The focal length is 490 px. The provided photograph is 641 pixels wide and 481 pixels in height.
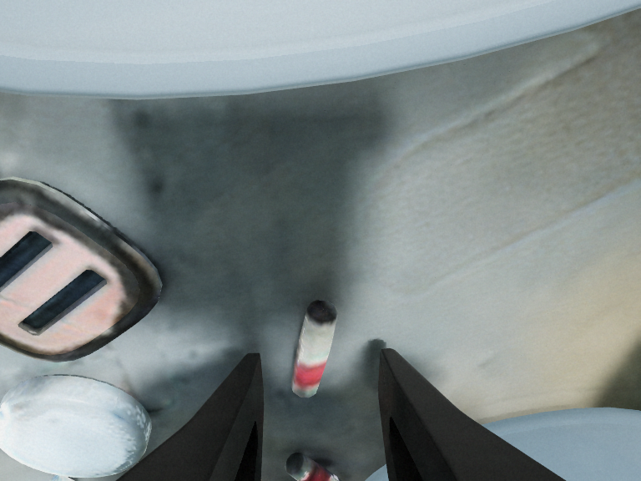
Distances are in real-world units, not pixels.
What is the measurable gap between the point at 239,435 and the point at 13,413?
0.074 m

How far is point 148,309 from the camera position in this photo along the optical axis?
0.352 ft

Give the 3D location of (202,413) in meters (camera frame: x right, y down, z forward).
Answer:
(-0.019, 0.028, 0.079)

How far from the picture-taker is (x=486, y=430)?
7.1cm

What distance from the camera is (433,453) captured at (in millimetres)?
69

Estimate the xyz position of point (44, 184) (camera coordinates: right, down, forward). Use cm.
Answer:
(-5.0, -1.0, 8.9)

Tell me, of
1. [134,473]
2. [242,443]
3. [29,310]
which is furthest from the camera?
[29,310]

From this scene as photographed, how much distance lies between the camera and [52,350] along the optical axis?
113 mm

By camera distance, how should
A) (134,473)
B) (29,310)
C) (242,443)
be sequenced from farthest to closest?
(29,310)
(242,443)
(134,473)

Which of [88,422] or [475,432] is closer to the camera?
[475,432]

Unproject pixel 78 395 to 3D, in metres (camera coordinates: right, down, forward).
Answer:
(-0.059, 0.038, 0.121)

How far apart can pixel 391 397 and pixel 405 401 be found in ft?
0.041

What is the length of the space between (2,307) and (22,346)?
0.012m

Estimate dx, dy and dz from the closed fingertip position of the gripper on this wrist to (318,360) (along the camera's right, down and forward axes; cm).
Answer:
(-0.1, -0.3, -0.1)

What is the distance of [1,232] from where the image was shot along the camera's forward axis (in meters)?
0.092

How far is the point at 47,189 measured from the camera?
0.291 ft

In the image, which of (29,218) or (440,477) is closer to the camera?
(440,477)

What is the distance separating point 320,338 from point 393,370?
0.019 metres

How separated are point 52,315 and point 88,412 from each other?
0.094 ft

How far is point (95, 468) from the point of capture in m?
0.137

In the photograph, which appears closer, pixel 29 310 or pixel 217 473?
pixel 217 473

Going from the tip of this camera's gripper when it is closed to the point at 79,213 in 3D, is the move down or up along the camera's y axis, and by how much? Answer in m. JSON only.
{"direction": "up", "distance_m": 0.035}

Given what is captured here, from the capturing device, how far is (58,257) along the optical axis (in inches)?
3.79

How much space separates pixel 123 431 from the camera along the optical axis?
0.127 meters

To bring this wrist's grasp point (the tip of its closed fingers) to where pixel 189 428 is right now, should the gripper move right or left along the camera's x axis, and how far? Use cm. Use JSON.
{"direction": "left", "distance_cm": 2.0}

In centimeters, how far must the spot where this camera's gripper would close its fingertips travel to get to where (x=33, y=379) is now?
7.3
